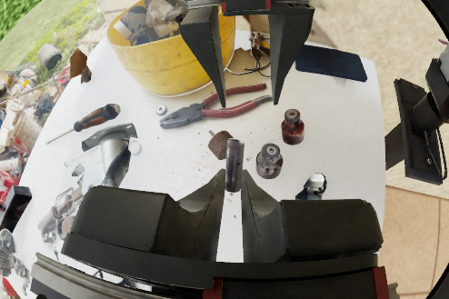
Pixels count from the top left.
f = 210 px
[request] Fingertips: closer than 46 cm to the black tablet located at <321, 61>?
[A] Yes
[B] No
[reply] A
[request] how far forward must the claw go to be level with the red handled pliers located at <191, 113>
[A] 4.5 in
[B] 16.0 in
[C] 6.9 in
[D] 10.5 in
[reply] C
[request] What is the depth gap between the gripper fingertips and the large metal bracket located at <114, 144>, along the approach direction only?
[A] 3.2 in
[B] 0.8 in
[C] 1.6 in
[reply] A
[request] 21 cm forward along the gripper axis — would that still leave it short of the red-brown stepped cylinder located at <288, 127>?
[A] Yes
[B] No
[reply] B
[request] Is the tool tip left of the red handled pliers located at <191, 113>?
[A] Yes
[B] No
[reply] B
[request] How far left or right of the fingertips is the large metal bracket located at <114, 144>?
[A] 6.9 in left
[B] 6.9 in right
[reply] A
